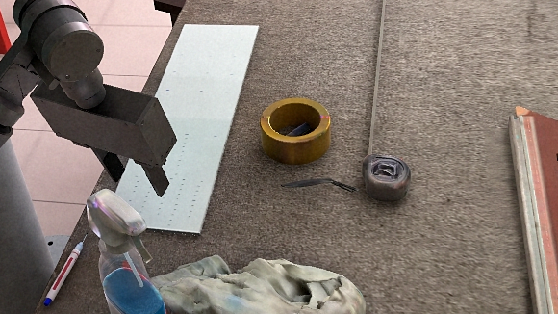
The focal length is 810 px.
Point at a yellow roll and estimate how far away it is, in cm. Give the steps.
Pixel: (306, 153)
Edge pixels: (260, 132), (329, 130)
Size in pixels = sqrt((329 - 260)^2 + (132 - 130)^2) = 69 px
Actual size ≈ 10.1 cm
Distance from the camera = focal length * actual size / size in pixels = 810 * 10.1 / 69 = 118.6 cm
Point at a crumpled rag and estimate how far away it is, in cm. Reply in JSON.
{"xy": [276, 305], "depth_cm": 94.8}
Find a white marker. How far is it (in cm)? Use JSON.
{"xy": [72, 260], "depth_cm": 108.8}
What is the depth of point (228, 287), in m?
0.985
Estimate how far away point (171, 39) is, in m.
1.486
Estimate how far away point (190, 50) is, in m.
1.444
